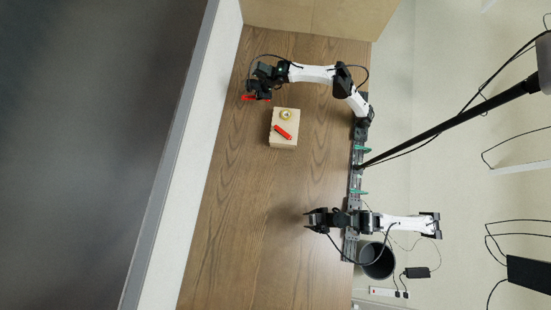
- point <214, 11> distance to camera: 0.952 meters
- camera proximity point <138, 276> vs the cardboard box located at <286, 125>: point <138, 276>
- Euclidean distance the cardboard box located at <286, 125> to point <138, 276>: 0.846 meters
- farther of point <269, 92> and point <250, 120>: point <250, 120>
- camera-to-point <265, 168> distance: 1.185 meters
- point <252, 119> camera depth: 1.250 meters
